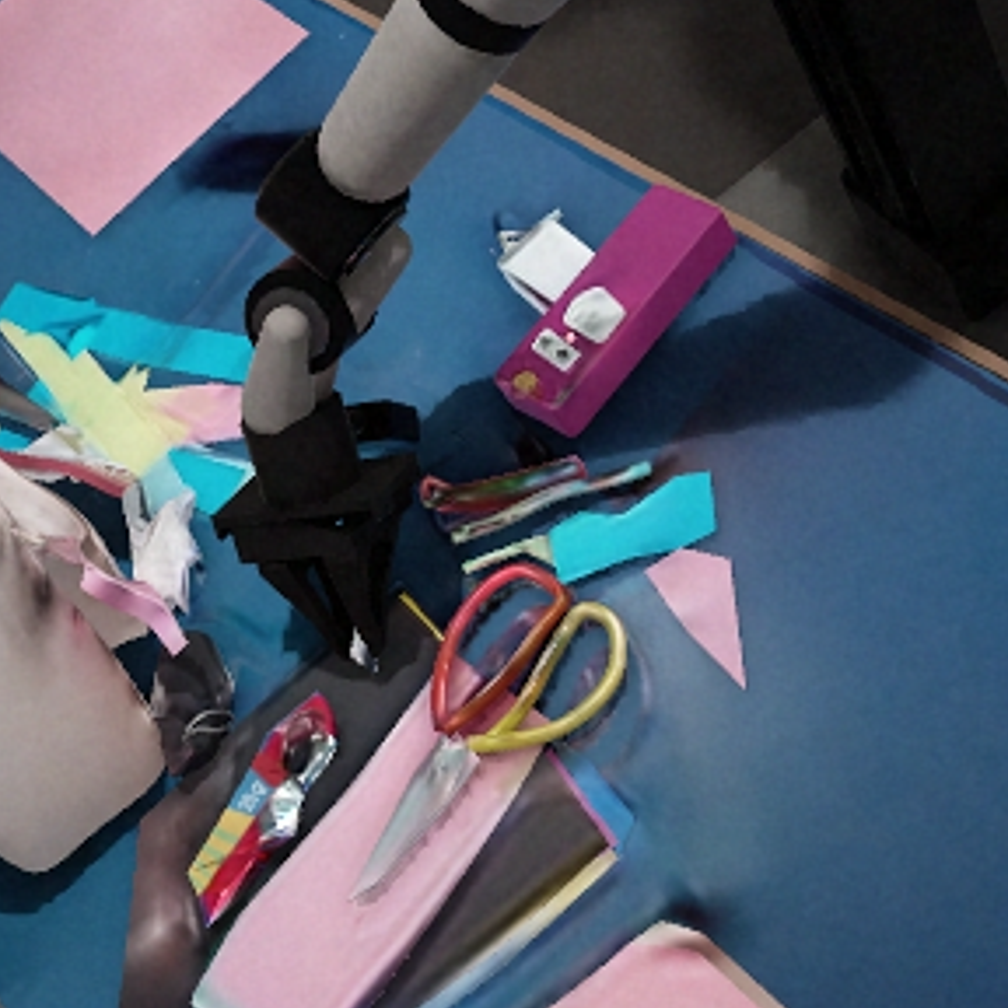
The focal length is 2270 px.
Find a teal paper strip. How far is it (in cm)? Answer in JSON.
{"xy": [596, 547], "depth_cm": 123.2}
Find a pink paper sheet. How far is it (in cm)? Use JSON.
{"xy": [320, 957], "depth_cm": 116.3}
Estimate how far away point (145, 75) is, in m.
1.661
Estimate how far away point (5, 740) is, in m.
1.208
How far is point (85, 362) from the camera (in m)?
1.509
